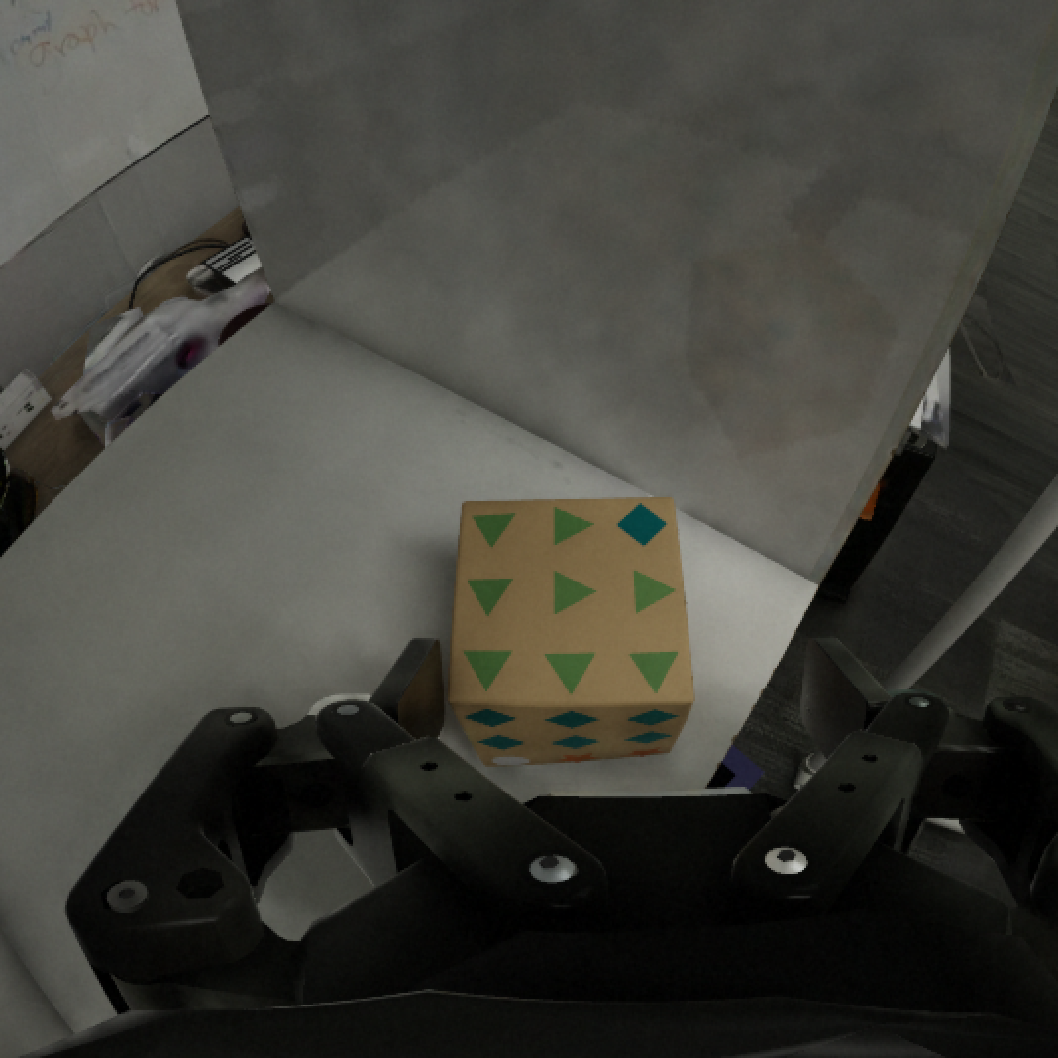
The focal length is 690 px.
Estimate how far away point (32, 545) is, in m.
0.24
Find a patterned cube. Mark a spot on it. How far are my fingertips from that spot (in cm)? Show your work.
Where the fingertips would meet: at (623, 660), depth ≈ 16.9 cm
Patterned cube: at (579, 633), depth ≈ 16.1 cm
Ahead = object depth - fingertip depth = 16.1 - 16.9 = -0.8 cm
Right of the fingertips ≈ -1.1 cm
Down from the fingertips ≈ -0.9 cm
Distance = sqrt(ahead^2 + right^2 + down^2) = sqrt((-0.8)^2 + (-1.1)^2 + (-0.9)^2) = 1.6 cm
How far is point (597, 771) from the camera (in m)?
0.20
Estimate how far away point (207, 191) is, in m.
1.01
